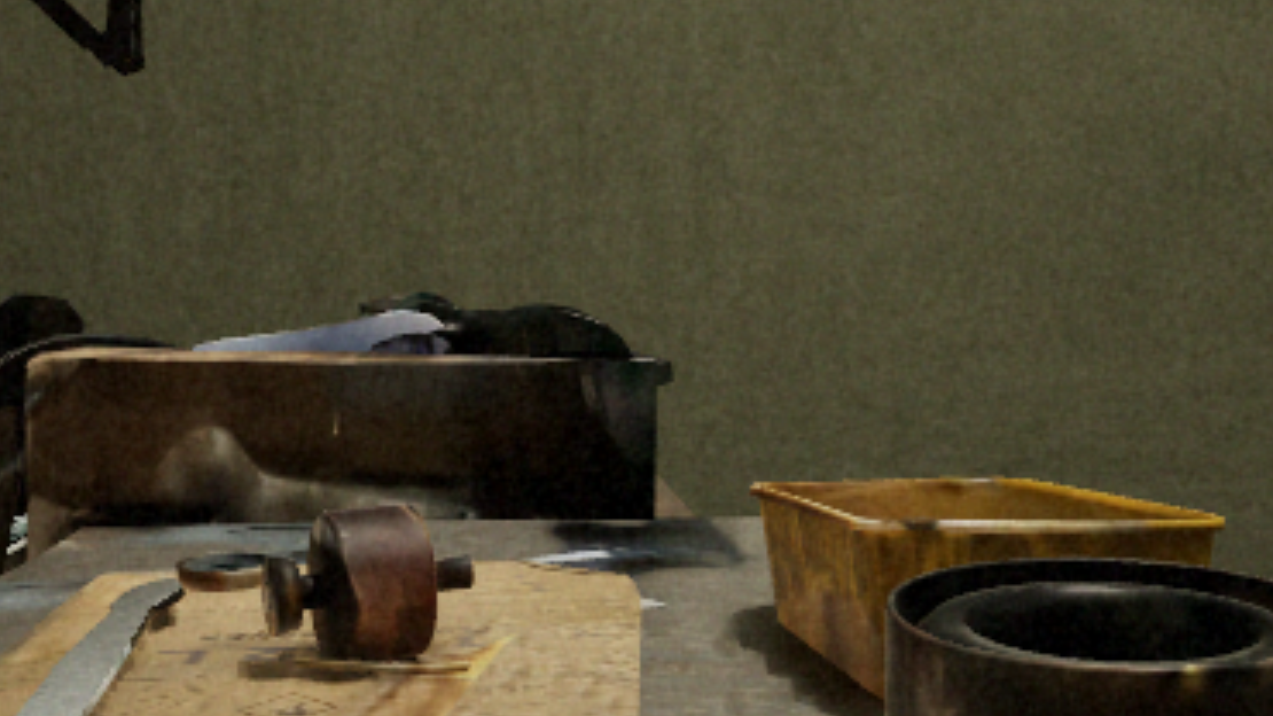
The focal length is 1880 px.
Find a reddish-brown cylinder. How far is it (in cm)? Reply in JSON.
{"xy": [349, 593], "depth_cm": 74.1}
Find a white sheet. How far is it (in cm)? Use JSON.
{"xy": [400, 321], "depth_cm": 110.5}
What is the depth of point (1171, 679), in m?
0.439
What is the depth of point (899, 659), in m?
0.480
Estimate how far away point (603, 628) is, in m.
0.831
